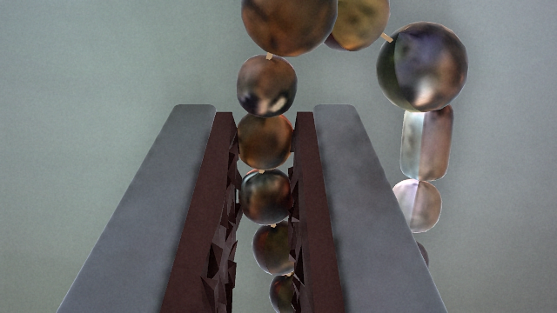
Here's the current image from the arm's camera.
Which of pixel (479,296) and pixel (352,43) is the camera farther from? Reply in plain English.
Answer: That's pixel (479,296).
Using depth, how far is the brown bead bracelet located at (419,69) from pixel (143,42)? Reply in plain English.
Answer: It's about 3.8 cm.
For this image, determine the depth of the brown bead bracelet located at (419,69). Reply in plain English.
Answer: 6.9 cm.
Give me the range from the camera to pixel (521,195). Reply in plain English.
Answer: About 9.0 cm from the camera.
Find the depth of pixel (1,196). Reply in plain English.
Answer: I'd estimate 9.0 cm.
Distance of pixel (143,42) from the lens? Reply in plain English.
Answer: Approximately 7.9 cm.
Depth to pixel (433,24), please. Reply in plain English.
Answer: The camera is 7.1 cm from pixel (433,24).
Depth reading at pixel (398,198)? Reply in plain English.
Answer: Approximately 7.7 cm.
